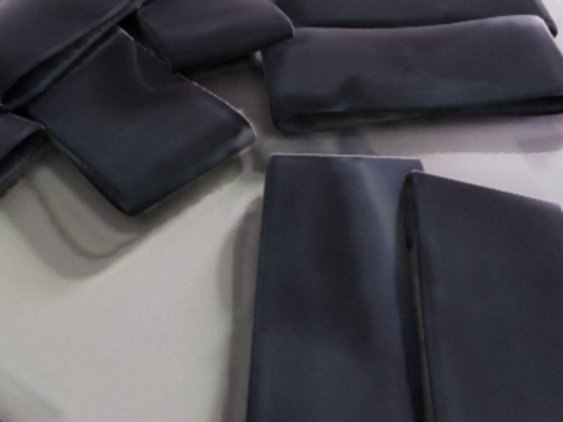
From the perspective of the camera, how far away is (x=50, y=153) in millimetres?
123

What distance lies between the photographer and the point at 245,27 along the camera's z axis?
5.14 inches

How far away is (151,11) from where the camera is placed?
0.454 feet

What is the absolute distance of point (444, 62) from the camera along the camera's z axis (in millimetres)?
130

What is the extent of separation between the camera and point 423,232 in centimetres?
9.7

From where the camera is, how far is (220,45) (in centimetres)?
12.8

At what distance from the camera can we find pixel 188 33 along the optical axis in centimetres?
12.9

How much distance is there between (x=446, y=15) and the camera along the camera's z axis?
143 mm
